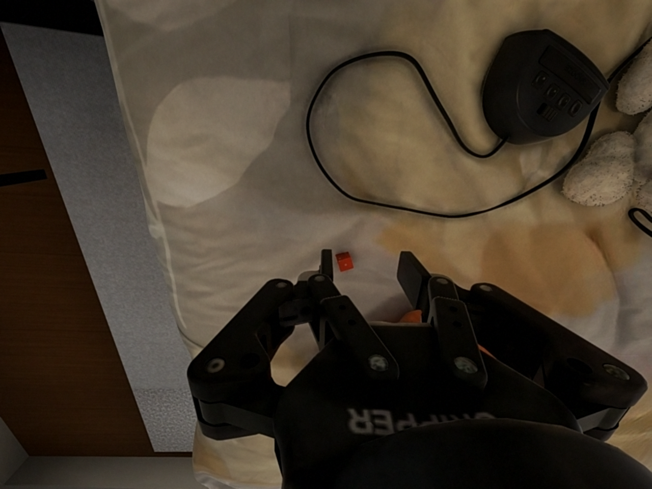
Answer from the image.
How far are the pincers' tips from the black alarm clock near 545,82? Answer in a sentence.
The distance from the fingertips to the black alarm clock near 545,82 is 214 mm.
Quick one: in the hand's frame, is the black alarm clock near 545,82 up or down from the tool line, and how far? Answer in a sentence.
In the gripper's own frame, the vertical correction needed to align with the black alarm clock near 545,82 is 123 mm up.
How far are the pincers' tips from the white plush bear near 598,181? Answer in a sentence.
The distance from the fingertips to the white plush bear is 239 mm.
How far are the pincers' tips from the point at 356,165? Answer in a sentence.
The distance from the fingertips to the point at 356,165 is 127 mm.
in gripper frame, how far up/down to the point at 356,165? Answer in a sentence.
The TCP, moving up or down in the tool frame to center on the point at 356,165, needs to go 54 mm up.
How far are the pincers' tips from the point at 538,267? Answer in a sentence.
The distance from the fingertips to the point at 538,267 is 257 mm.
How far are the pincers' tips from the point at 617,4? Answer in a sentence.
The distance from the fingertips to the point at 617,4 is 301 mm.
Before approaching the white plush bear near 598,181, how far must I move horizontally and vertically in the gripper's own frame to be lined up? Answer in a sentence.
To line the gripper up with the white plush bear near 598,181 in its own frame, it should move 222 mm to the right and 44 mm up.
